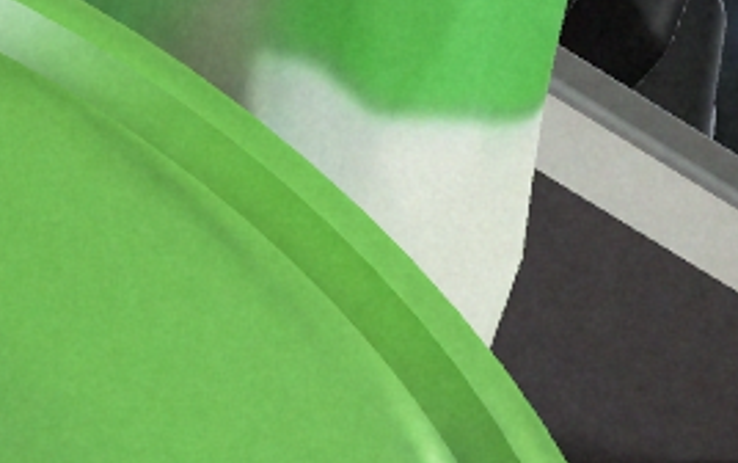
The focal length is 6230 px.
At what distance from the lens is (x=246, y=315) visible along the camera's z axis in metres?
0.574

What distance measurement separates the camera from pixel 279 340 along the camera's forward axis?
0.574m

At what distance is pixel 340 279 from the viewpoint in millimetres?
584

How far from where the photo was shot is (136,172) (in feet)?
1.909

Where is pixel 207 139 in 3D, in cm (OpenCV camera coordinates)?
(-1.5, -0.9, 58.7)

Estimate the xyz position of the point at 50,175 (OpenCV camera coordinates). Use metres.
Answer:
(-0.029, -0.005, 0.574)

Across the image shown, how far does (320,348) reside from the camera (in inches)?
22.72

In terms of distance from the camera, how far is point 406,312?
0.582 m

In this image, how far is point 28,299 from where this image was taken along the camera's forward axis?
55.8cm

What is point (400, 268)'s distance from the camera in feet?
1.924

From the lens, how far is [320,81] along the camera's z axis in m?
0.623

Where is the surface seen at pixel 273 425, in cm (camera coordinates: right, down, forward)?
(-0.9, 1.8, 56.4)

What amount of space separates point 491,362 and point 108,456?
50 mm

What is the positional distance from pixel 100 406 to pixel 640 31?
60.9cm
